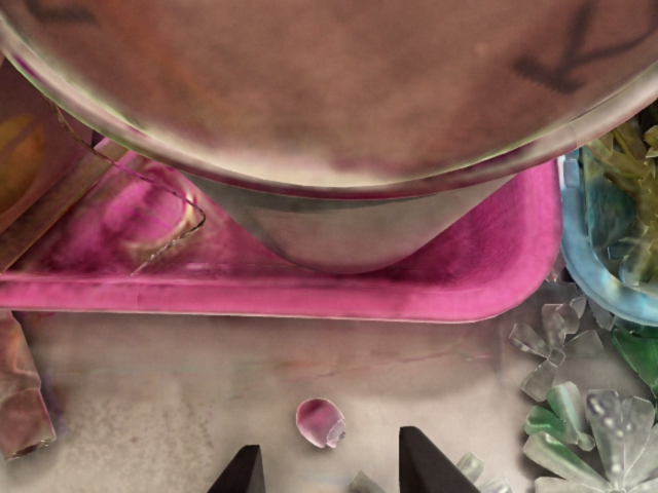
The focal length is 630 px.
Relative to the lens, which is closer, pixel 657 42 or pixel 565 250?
pixel 657 42

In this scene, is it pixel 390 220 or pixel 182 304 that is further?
pixel 182 304

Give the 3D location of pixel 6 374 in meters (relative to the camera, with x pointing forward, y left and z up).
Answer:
(0.121, 0.062, -0.025)

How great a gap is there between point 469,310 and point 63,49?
8.3 cm

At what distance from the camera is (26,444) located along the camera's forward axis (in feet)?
0.39

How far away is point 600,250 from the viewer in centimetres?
13.0

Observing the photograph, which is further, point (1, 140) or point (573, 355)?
point (573, 355)

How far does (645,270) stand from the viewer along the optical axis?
11.1cm

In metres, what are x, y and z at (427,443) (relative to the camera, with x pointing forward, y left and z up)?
(0.097, -0.015, -0.030)

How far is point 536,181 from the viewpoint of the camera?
0.385 feet

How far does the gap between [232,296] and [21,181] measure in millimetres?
42

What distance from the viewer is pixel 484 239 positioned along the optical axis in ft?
0.44

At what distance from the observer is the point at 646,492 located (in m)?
0.12

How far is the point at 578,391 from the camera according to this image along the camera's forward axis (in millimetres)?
125

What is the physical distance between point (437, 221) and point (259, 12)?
0.178ft

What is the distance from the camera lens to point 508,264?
0.385ft

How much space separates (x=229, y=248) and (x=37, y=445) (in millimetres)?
55

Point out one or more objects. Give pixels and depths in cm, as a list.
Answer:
- small shiny decoration [574, 429]: 12.4 cm
- blue plastic basket [574, 202]: 11.6 cm
- translucent bow [576, 350]: 12.9 cm
- thin brown strand [69, 128]: 8.4 cm
- brown strip [64, 196]: 11.5 cm
